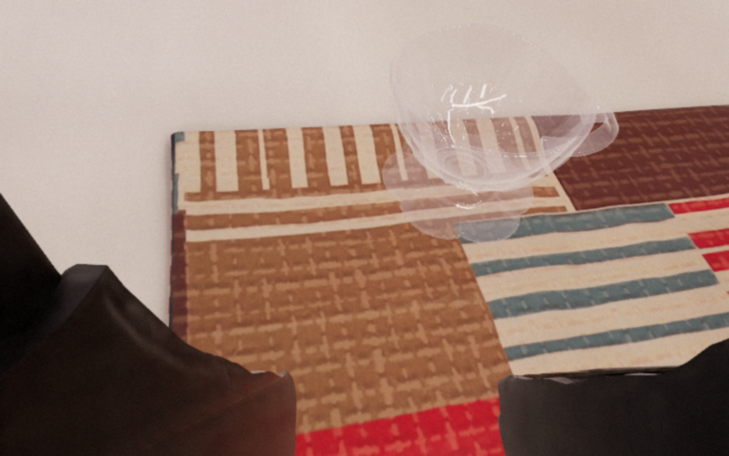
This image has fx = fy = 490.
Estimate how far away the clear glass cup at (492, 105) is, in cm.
28.9
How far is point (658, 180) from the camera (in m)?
0.345
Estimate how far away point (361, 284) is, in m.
0.269
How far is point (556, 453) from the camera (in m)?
0.076
